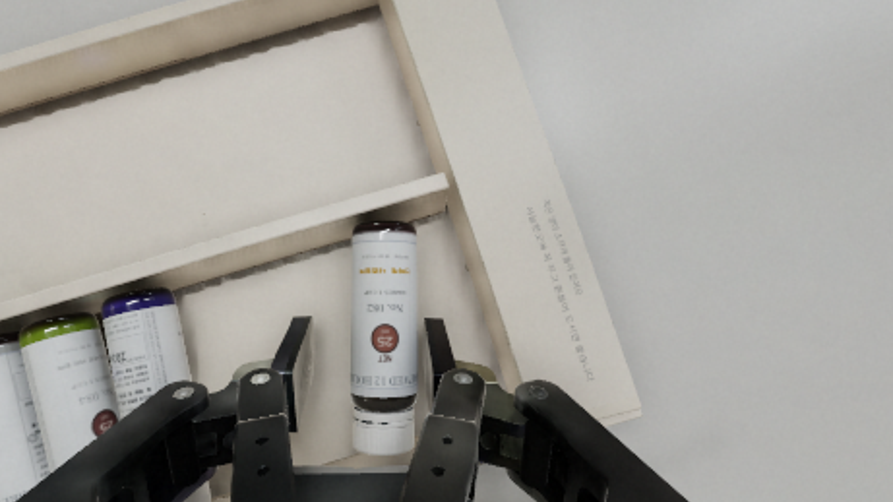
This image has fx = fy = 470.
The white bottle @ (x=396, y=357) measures 0.023 m across.
